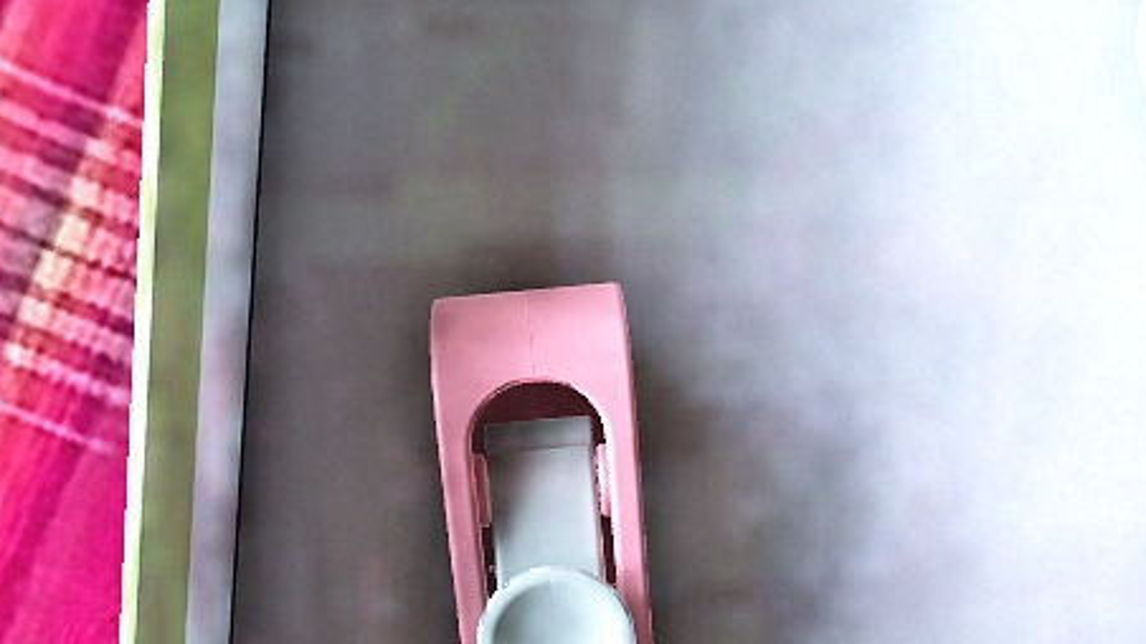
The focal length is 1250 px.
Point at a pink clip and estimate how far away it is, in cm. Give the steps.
Position in the image: (566, 470)
Endpoints: (453, 584), (646, 567)
Apparent size = sqrt((646 - 453)^2 + (584 - 567)^2) = 194 px
Real size: about 1.7 cm
Depth = focal length * real size / apparent size = 1250 * 1.7 / 194 = 11.0 cm
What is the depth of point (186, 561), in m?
0.11
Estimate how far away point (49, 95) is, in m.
0.13
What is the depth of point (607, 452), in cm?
11.1
